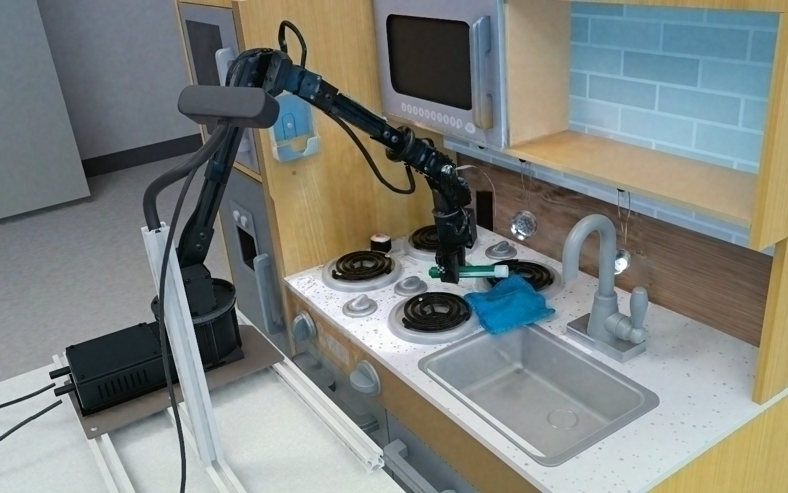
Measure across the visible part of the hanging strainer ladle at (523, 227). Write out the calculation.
Actual size ~ 4.9 cm
Opposite edges: (523, 210), (523, 240)
Apparent size = 240 - 210 = 30 px
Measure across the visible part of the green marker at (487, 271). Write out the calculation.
Actual size ~ 7.0 cm
Opposite edges: (459, 272), (508, 271)
Apparent size = sqrt((508 - 459)**2 + (272 - 271)**2) = 49 px
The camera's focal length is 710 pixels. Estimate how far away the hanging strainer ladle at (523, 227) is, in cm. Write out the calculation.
Distance from the camera = focal length * actual size / apparent size = 710 * 4.9 / 30 = 116.0 cm
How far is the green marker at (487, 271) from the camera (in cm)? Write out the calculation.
Distance from the camera = focal length * actual size / apparent size = 710 * 7.0 / 49 = 101.4 cm
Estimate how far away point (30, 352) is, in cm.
225.3
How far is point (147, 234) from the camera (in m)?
0.595
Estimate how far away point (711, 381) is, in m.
0.865
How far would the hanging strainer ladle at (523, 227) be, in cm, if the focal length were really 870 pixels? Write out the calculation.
Distance from the camera = focal length * actual size / apparent size = 870 * 4.9 / 30 = 142.1 cm
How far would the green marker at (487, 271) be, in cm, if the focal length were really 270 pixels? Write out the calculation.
Distance from the camera = focal length * actual size / apparent size = 270 * 7.0 / 49 = 38.6 cm
